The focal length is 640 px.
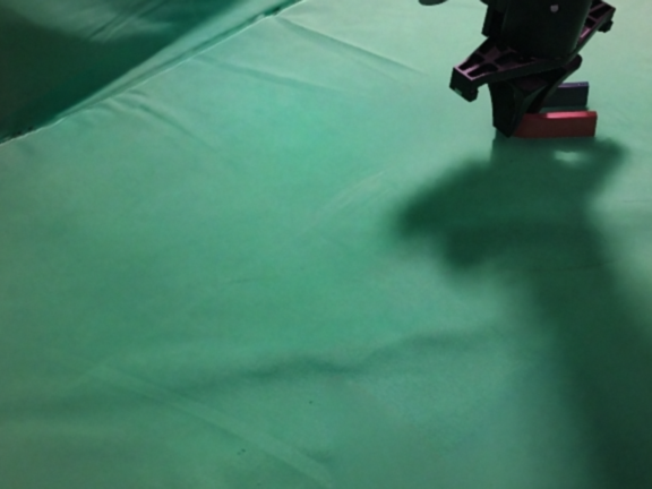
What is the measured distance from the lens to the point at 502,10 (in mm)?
483

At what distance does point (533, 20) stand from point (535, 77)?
0.052 m

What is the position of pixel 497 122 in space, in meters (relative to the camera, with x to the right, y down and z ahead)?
(0.149, -0.106, 0.558)

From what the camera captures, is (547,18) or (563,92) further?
(563,92)

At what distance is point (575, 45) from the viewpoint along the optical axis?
484mm

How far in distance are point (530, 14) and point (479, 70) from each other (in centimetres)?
5.1

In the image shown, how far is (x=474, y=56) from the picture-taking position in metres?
0.482

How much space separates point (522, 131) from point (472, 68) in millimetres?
110

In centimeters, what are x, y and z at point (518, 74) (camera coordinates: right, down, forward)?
(14.2, -12.6, 47.5)

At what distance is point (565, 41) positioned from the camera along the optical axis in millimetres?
468

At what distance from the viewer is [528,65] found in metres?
0.472

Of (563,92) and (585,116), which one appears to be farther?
(563,92)

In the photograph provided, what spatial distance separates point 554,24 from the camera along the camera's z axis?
0.455m

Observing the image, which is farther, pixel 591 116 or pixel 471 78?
pixel 591 116

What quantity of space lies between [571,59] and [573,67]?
0.057 ft

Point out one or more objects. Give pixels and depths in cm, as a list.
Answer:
- magnet (585, 123): 53.7 cm

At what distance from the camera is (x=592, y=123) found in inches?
21.12

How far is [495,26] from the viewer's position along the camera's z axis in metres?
0.503
